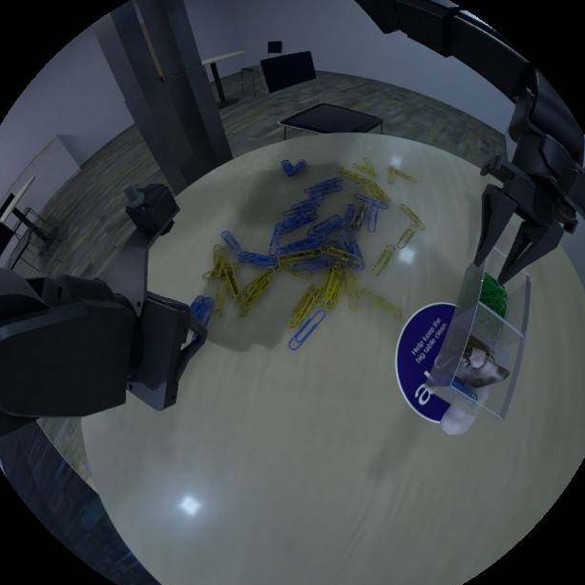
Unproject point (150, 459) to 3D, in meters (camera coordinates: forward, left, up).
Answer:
(0.170, 0.153, -0.180)

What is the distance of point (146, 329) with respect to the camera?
0.119 metres

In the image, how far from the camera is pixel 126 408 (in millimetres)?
196

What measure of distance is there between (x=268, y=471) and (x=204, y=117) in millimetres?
551

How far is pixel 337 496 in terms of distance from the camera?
0.149m

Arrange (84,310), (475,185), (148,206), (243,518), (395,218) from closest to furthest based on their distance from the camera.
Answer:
1. (84,310)
2. (148,206)
3. (243,518)
4. (395,218)
5. (475,185)

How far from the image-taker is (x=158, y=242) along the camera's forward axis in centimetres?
29.4

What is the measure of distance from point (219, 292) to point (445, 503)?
13.33 inches

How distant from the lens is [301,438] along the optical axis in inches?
7.01

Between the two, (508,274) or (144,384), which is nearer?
(144,384)

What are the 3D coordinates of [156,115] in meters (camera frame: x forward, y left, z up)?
(0.252, 0.219, 0.290)

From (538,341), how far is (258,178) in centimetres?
47.6

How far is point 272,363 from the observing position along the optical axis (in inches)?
8.29

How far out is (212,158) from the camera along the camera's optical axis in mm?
433

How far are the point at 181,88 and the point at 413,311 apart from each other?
0.521 metres

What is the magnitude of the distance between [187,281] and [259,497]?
0.248 metres

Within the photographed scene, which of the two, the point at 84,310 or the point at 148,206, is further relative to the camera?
the point at 148,206

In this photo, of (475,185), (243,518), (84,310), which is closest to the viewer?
(84,310)

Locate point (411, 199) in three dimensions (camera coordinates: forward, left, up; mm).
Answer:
(289, -173, 136)

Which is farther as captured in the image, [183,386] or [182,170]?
[182,170]

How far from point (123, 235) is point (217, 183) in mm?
1605

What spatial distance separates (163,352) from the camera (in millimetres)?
115

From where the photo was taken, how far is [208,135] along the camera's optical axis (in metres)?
0.373
